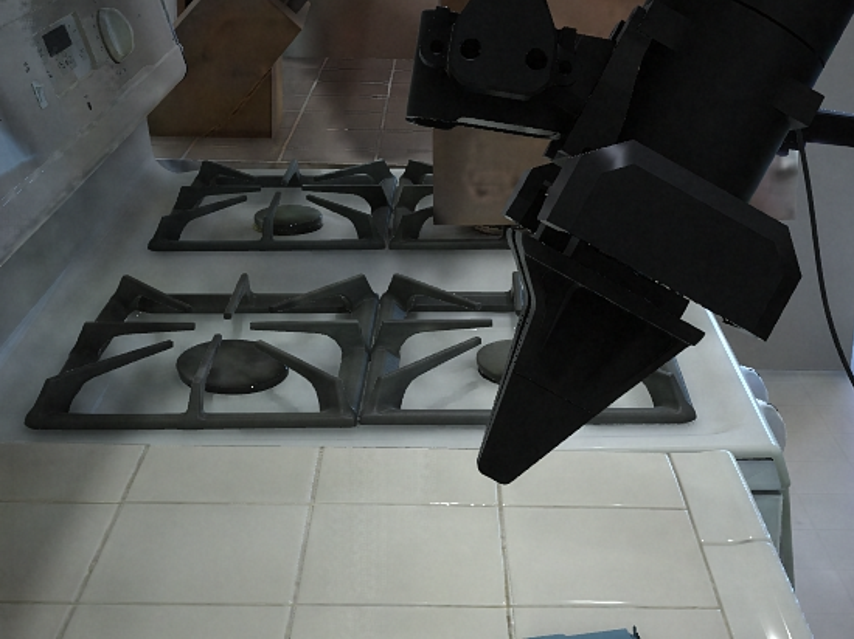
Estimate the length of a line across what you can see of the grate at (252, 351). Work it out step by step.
Real span ≈ 22.8 cm
Edge pixels: (70, 351), (371, 351)
Span in pixels = 371 - 70 = 301 px
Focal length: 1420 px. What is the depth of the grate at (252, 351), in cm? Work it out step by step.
Distance from the camera = focal length · real span / span in pixels = 1420 · 22.8 / 301 = 107.6 cm
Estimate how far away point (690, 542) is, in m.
0.81
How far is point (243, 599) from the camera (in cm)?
73.9
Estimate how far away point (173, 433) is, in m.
0.96
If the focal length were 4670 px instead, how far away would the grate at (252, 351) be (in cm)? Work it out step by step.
Distance from the camera = focal length · real span / span in pixels = 4670 · 22.8 / 301 = 353.7 cm
